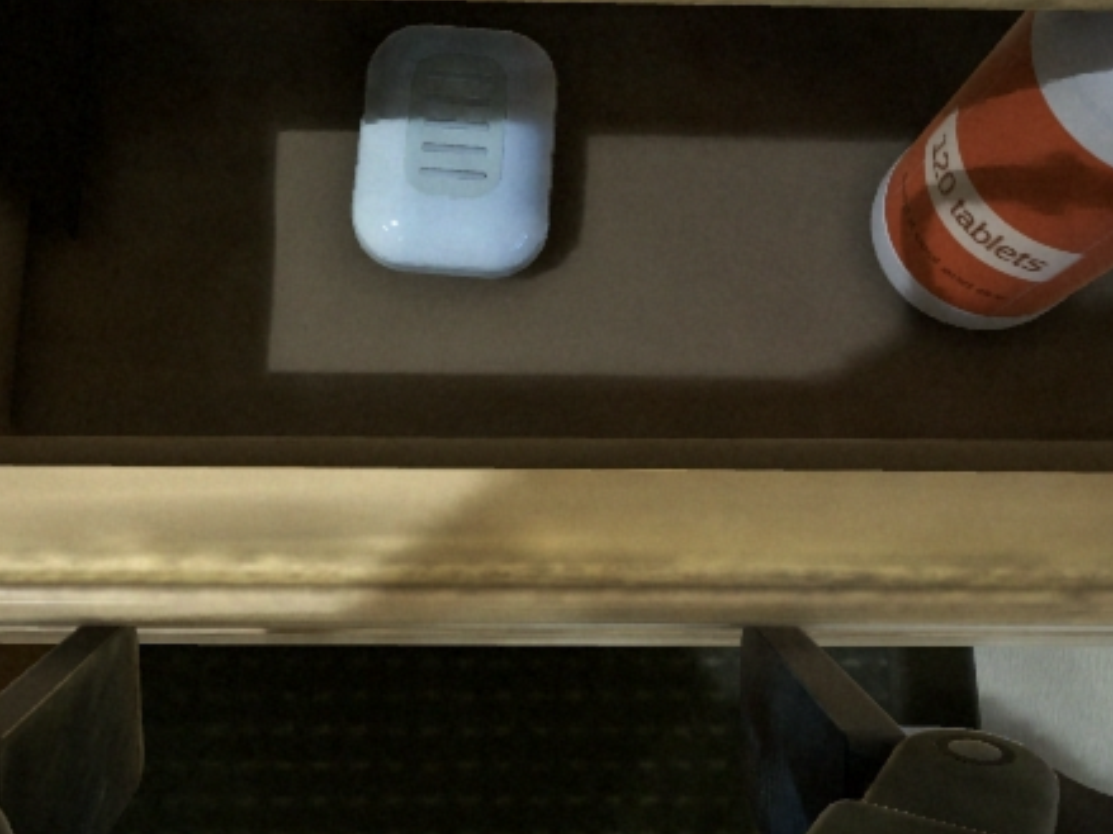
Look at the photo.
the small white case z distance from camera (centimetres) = 22.0
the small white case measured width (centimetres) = 4.5
